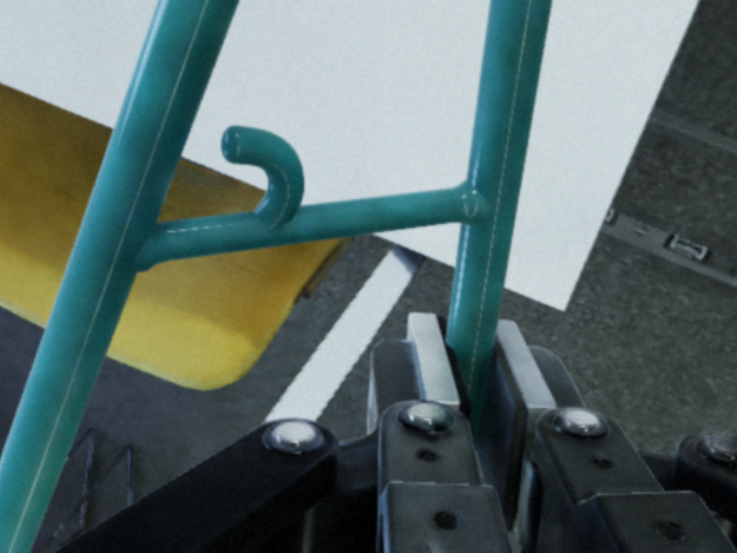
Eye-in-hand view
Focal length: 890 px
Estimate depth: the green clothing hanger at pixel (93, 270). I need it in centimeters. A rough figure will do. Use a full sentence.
In this image, the depth of the green clothing hanger at pixel (93, 270) is roughly 11 centimeters.
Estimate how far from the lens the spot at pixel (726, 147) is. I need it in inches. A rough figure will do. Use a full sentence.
The camera is separated from the spot at pixel (726, 147) by 49 inches.
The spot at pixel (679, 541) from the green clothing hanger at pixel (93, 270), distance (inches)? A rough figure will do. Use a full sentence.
The green clothing hanger at pixel (93, 270) lies at a distance from the spot at pixel (679, 541) of about 3 inches.
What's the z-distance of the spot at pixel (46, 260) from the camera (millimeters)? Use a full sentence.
Relative to the camera, the spot at pixel (46, 260) sits at a depth of 858 millimeters.
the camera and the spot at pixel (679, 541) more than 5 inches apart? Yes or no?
no
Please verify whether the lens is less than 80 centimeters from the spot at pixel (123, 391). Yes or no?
no
